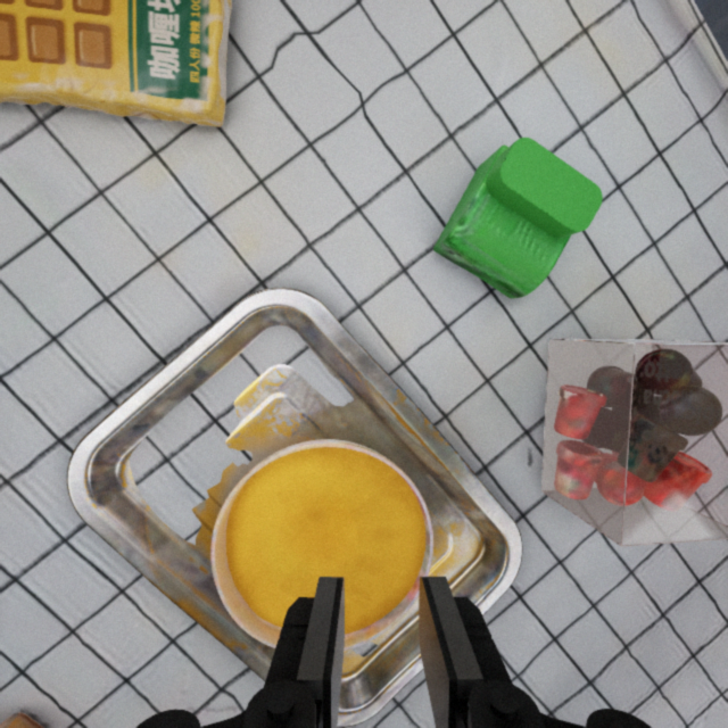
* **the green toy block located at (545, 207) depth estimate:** 23 cm
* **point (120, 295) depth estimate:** 25 cm
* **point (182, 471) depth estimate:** 27 cm
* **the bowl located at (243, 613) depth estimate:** 23 cm
